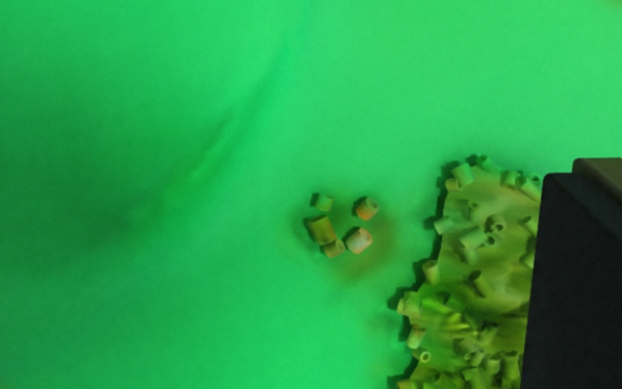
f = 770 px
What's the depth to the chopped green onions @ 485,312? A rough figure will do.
21 cm

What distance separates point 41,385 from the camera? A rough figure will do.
22 cm

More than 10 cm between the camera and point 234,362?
yes

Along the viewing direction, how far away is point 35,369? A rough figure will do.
22 cm

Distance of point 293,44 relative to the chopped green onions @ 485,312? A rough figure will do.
9 cm

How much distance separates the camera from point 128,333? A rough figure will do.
22 cm

